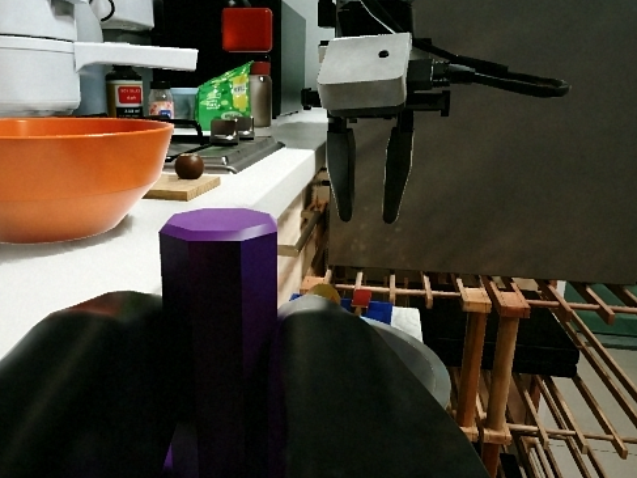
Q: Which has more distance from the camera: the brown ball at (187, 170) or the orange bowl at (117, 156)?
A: brown ball
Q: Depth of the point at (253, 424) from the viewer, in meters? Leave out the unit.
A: 0.072
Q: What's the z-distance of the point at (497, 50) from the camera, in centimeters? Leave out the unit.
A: 69.7
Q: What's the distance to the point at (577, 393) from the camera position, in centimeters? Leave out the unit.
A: 177.8
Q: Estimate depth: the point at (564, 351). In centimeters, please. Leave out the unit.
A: 88.7
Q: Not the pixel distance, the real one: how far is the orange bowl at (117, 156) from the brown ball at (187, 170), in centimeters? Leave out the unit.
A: 17.5
